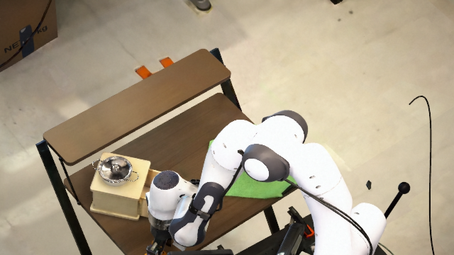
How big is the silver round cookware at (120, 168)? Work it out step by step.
Actual size ≈ 9.8 cm
Endpoints: (99, 168), (132, 168)
Size in the image = 132 - 99 = 33 px
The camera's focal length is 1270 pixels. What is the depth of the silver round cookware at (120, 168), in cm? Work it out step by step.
Distance = focal length · actual size / size in the image = 1270 · 9.8 / 33 = 377.2 cm
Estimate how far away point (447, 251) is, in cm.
466.8
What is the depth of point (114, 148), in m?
4.904
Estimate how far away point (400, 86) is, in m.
5.194
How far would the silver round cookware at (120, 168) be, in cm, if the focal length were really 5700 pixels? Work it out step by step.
Distance = focal length · actual size / size in the image = 5700 · 9.8 / 33 = 1692.7 cm
